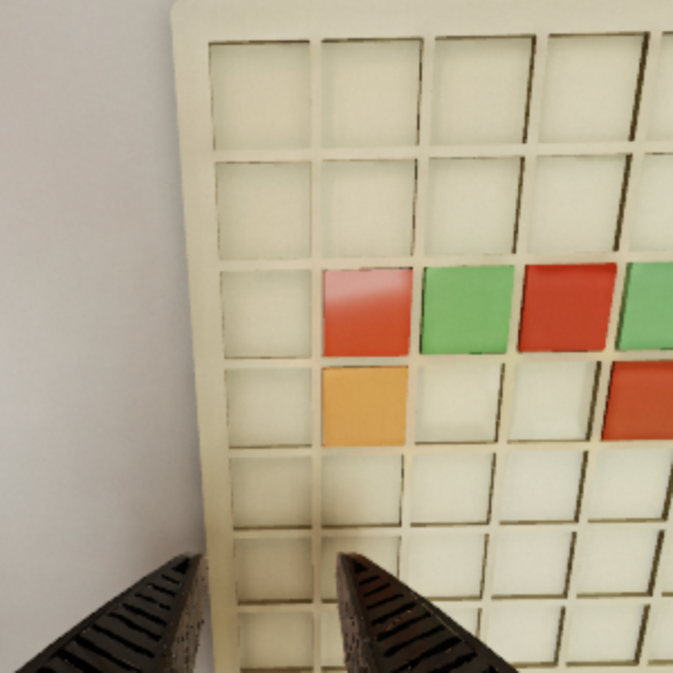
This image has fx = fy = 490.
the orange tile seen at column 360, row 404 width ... 2.5cm
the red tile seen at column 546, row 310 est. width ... 2.6cm
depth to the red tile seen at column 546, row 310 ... 14.3cm
